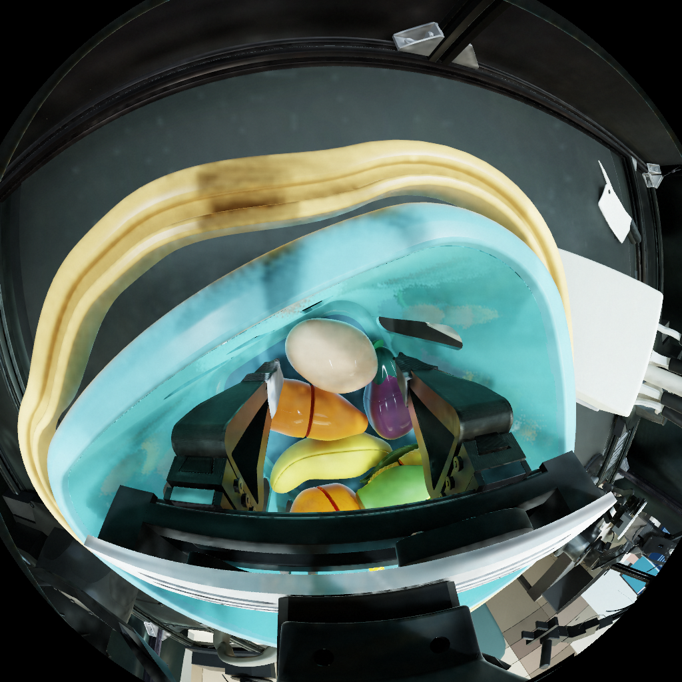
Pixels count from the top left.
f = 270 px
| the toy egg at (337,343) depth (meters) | 0.139 |
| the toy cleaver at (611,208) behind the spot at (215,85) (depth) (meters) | 0.083 |
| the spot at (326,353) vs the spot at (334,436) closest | spot at (326,353) |
